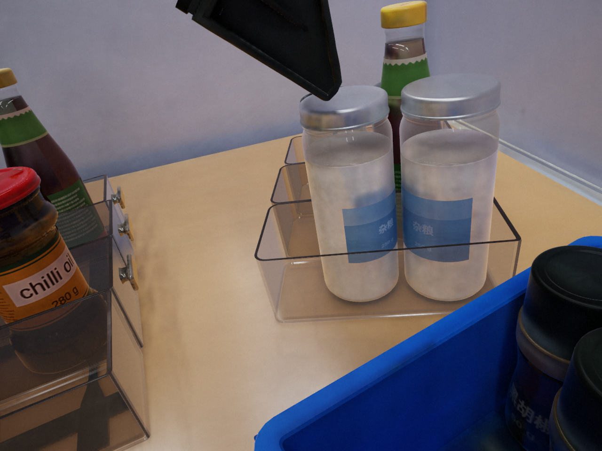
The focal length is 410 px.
Question: Which of these two is further from the camera: pixel [330, 430], pixel [534, 85]?
Answer: I'd go with pixel [534, 85].

Question: Which of these two is further from the camera: pixel [155, 188], pixel [83, 195]?
Answer: I'd go with pixel [155, 188].

Question: Which of these two is further from the camera: pixel [7, 219], pixel [162, 65]?
Answer: I'd go with pixel [162, 65].

Question: For this image, determine the depth of pixel [143, 56]. (in inches)
Answer: Looks like 24.5 in.

Question: how far between pixel [162, 65] and pixel [330, 430]
(in inches)
Answer: The distance is about 24.3 in.

Question: how far pixel [155, 188] from pixel [83, 195]
(in inches)
Answer: It's about 6.0 in.

Question: Pixel [143, 56] is how far from pixel [7, 219], in inches?
Answer: Around 17.9 in, point to point.

